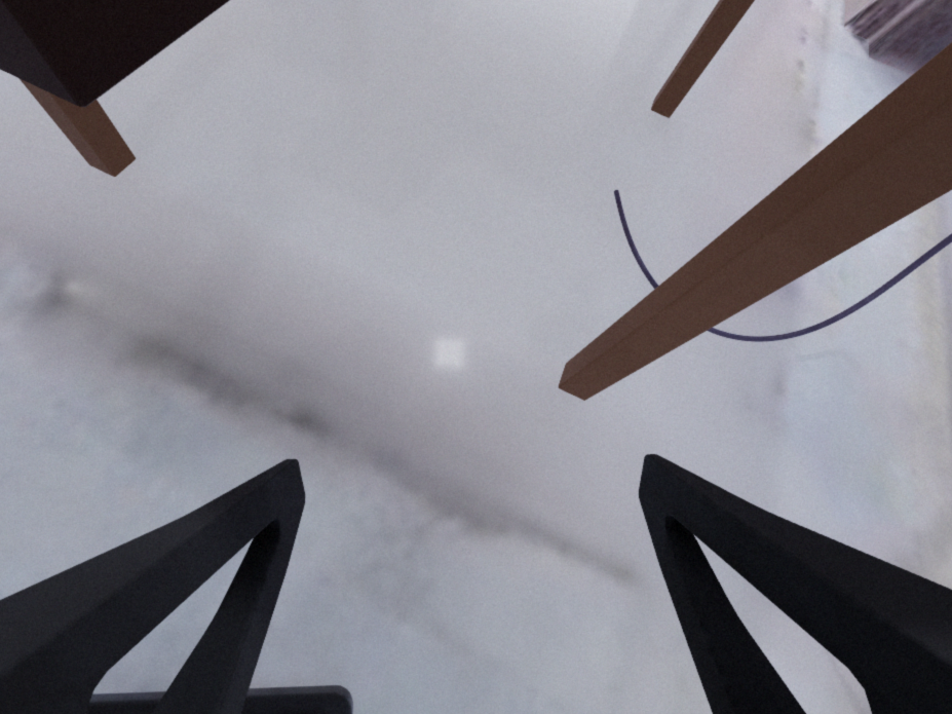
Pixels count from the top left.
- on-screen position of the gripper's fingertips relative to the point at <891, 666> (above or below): above
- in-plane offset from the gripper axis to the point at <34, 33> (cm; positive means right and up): [-25, 14]
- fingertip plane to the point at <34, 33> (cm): 19
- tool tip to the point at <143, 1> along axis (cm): 26
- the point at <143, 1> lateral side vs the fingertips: left
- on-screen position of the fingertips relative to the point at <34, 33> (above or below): below
